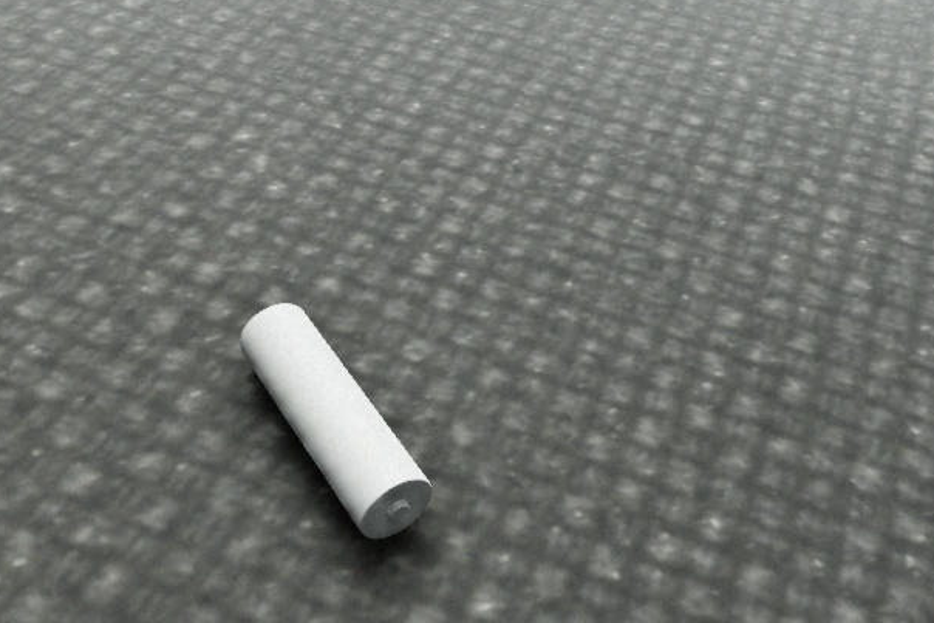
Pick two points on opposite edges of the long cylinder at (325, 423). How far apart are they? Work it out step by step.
Real span ≈ 1.4 cm
Edge pixels: (301, 440), (366, 397)
Span in the image = √((366 − 301)² + (440 − 397)²) = 78 px
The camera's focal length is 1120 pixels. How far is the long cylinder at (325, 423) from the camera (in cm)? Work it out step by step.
Depth = focal length × real span / span in the image = 1120 × 1.4 / 78 = 20.1 cm
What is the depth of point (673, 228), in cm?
27.2
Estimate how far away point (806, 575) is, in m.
0.201
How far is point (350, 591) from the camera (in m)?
0.191
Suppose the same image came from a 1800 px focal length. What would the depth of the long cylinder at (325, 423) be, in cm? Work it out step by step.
Depth = focal length × real span / span in the image = 1800 × 1.4 / 78 = 32.3 cm
